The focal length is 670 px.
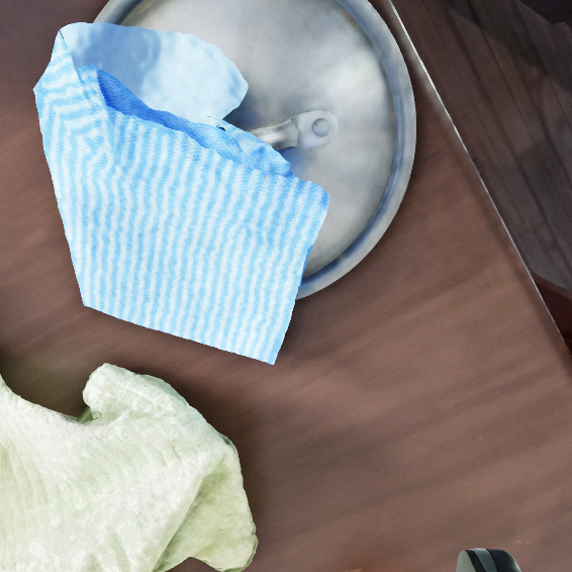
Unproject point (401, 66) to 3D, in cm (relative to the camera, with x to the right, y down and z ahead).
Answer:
(5.9, -11.3, 35.5)

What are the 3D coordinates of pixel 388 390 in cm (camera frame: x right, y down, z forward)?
(6.2, 6.4, 41.1)

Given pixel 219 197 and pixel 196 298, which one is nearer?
pixel 219 197

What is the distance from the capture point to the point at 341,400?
41.4 cm

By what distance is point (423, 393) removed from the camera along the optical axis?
410mm

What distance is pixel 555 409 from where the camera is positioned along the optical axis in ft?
1.34

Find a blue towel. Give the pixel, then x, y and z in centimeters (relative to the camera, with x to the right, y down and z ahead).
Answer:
[232,276], at (-3.0, -0.5, 37.3)

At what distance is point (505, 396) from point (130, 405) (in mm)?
224

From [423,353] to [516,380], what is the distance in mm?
58

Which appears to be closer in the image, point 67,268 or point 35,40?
point 35,40

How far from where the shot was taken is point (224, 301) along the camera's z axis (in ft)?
1.27

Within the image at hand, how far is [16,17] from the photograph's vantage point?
36.3 centimetres

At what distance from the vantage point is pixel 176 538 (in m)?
0.38

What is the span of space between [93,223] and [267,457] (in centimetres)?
18.4

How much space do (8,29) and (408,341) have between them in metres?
0.28

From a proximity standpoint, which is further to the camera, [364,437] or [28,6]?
[364,437]

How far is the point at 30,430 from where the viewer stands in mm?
380

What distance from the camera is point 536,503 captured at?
1.399 feet
